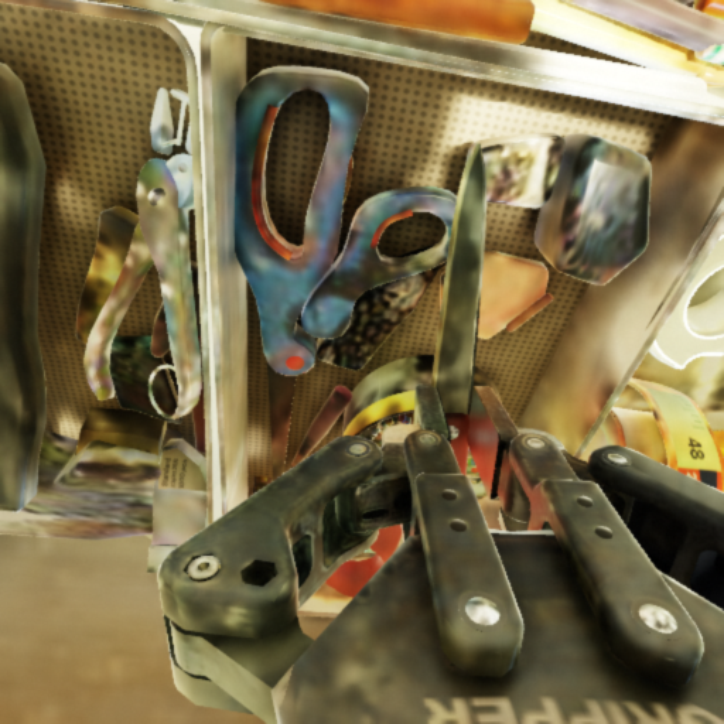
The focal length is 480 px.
Tell me how far into the scene the blue scissors near column 289, row 287 sits, measured from the camera. In centimetres, please. Reply in plain English.
It's roughly 18.4 centimeters from the lens.

camera distance: the spot at column 586, row 505 less than the spot at column 154, row 198? Reply YES or NO.
YES

Please compute the straight-line distance between the blue scissors near column 289, row 287 and the spot at column 123, row 62. In centimetres, please. Reply in plain English.
9.0 centimeters or so.

From the viewpoint of this shot, is the spot at column 180, row 419 under 16 centimeters away? Reply YES or NO.
NO

The spot at column 314, row 214 — depth in centimetres? Reply in plain English.
Close to 16.7 centimeters.

The spot at column 123, row 62 is how far from the camera in centimetres? Reply in plain English.
15.8 centimeters, roughly.

Of the two, the spot at column 324, row 282 and the spot at column 470, row 337, which one is farther back? Reply in plain English.
The spot at column 324, row 282, I'd say.

The spot at column 314, row 214 is how far from the spot at column 180, row 419 in centimetres? Reply in plain English.
The distance is about 12.6 centimeters.

